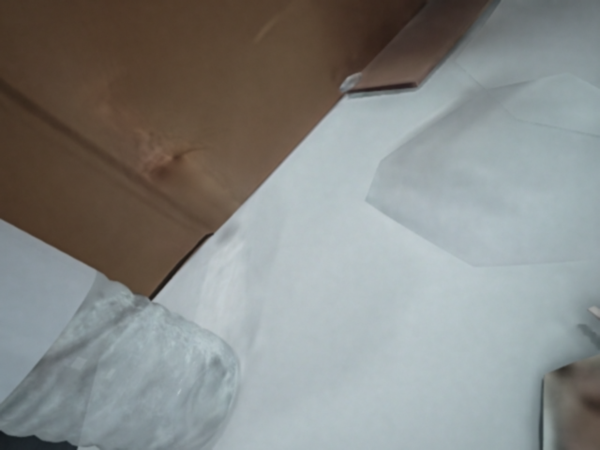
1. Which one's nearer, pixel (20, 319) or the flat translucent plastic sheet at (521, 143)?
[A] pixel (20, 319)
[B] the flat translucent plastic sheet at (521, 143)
A
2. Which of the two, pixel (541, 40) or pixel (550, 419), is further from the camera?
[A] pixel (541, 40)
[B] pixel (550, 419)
A
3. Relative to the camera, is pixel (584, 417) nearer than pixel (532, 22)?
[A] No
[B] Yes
B
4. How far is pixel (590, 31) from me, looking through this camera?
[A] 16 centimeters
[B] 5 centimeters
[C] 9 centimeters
A
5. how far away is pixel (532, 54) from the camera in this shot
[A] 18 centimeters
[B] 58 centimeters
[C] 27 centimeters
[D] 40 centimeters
A
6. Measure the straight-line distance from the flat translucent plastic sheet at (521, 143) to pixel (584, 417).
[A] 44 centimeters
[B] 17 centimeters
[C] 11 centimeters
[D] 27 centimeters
C
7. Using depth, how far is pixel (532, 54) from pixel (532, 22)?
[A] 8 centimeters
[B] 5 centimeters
B
